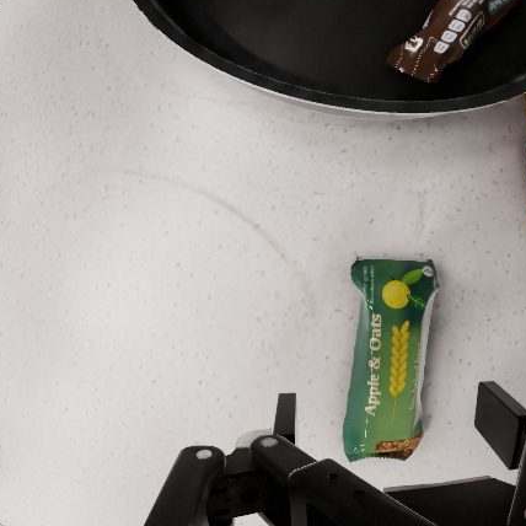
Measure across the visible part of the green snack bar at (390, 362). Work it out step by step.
Actual size ≈ 12.3 cm
Edge pixels: (385, 458), (396, 257)
Size in the image = √((396 − 385)² + (458 − 257)²) = 201 px
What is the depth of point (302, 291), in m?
0.243
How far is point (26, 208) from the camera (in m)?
0.229
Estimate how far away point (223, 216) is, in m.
0.233
